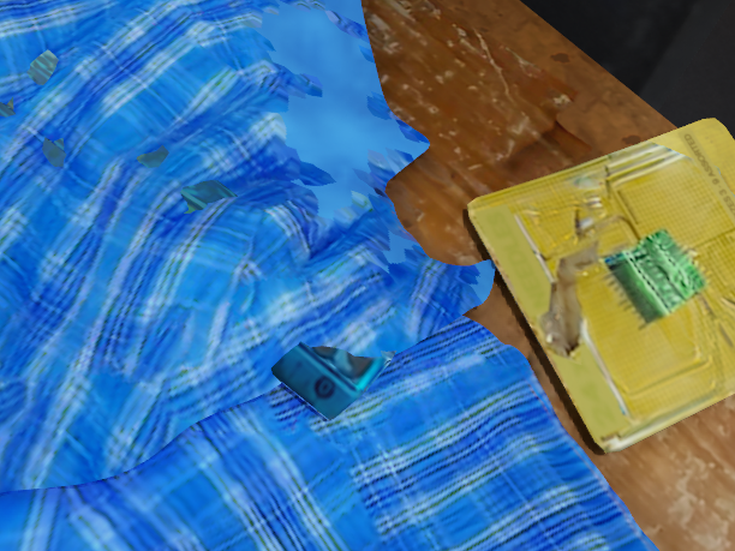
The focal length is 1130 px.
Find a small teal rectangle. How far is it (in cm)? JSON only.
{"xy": [314, 367], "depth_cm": 35.2}
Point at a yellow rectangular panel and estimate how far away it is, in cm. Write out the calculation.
Pixel: (649, 310)
Endpoints: (599, 157), (731, 394)
Span in the image = sqrt((731 - 599)**2 + (394 - 157)**2) = 271 px
Real span ~ 10.0 cm
Depth = focal length * real span / span in the image = 1130 * 10.0 / 271 = 41.7 cm
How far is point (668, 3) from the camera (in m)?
0.576
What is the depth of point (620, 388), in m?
0.381
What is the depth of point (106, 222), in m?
0.360
